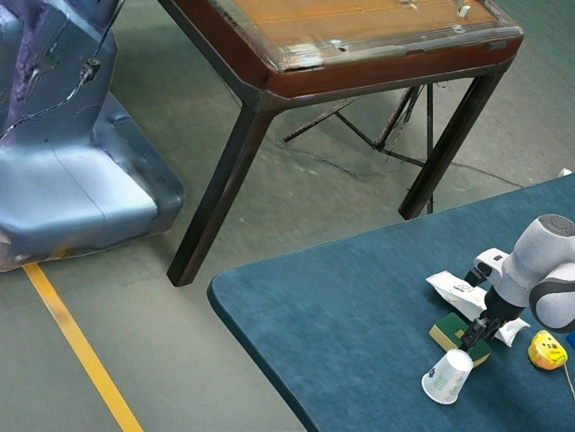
**What's the camera depth reading for the white paper cup at [458, 365] (cm)? Leave out the unit.**
226

**Does the spot at [131, 407] appear closer to the camera than the yellow tape measure at [554, 358] in this picture?**
no

**Compare the spot at [292, 167] with the spot at [355, 356]: which one is closer to the camera?**
spot at [355, 356]

**How much further from the lens than the spot at [352, 338] is the spot at [334, 7] (cm)? Leave out the unit.**
90

**Where along the depth axis is the spot at [569, 246], counting from the camera (cm)? Leave out the unit.**
218

